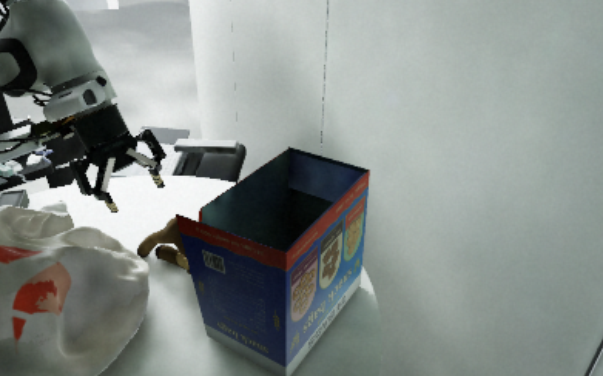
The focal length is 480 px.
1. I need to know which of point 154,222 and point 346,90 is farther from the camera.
Point 346,90
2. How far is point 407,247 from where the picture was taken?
116.1 cm
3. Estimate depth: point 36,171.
114.3 cm
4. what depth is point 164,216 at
102.7 cm
